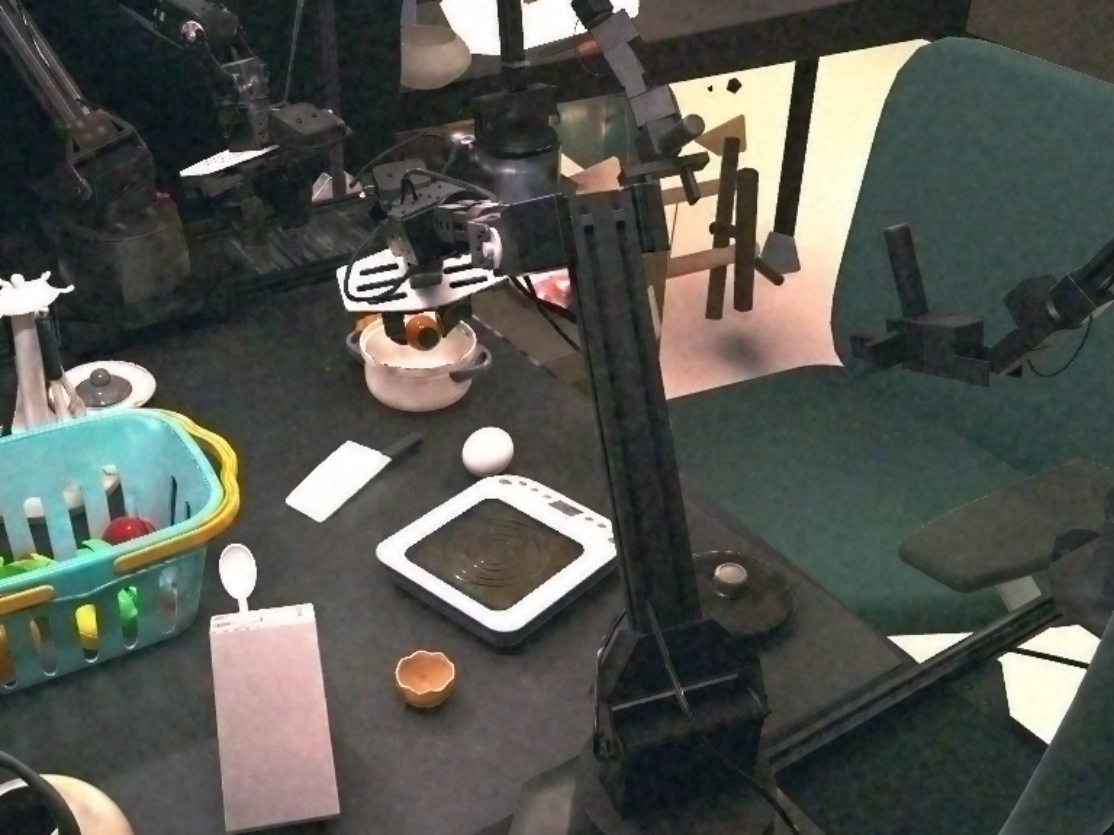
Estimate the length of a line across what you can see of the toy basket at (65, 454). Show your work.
Actual size ≈ 20.1 cm
Opposite edges: (119, 410), (119, 654)
Size in pixels = 654 − 410 = 244 px
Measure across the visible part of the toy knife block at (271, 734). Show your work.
Actual size ≈ 14.4 cm
Opposite edges: (256, 610), (283, 826)
Size in pixels = √((283 − 256)² + (826 − 610)²) = 218 px
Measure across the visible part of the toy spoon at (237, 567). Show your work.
Actual size ≈ 4.9 cm
Opposite edges: (232, 543), (246, 611)
Size in pixels = √((246 − 232)² + (611 − 543)²) = 69 px
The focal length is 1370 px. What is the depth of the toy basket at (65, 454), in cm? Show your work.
Depth = focal length × actual size ÷ size in pixels = 1370 × 20.1 ÷ 244 = 112.9 cm
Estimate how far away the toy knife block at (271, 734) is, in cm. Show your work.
Depth = focal length × actual size ÷ size in pixels = 1370 × 14.4 ÷ 218 = 90.5 cm
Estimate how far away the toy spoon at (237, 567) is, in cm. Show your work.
Depth = focal length × actual size ÷ size in pixels = 1370 × 4.9 ÷ 69 = 97.3 cm
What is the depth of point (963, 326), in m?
1.175
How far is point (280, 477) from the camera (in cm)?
127.1
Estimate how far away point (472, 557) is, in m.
1.129
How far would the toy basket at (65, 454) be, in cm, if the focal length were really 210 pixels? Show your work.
Depth = focal length × actual size ÷ size in pixels = 210 × 20.1 ÷ 244 = 17.3 cm
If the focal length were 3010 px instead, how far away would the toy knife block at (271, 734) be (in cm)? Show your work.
Depth = focal length × actual size ÷ size in pixels = 3010 × 14.4 ÷ 218 = 198.8 cm
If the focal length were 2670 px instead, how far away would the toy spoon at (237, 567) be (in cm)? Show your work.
Depth = focal length × actual size ÷ size in pixels = 2670 × 4.9 ÷ 69 = 189.6 cm
